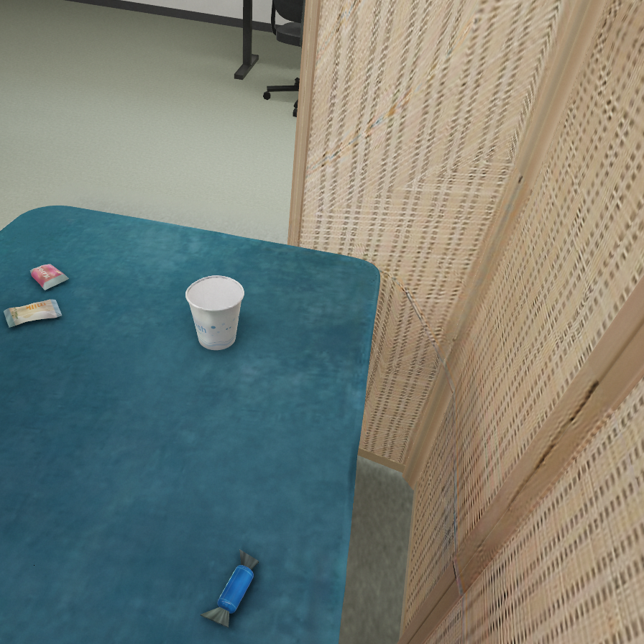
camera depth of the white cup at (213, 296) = 31.2 inches
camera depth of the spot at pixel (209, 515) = 23.1 inches
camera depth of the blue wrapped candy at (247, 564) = 21.3 inches
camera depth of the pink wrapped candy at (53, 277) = 33.6 inches
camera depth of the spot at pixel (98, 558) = 21.2 inches
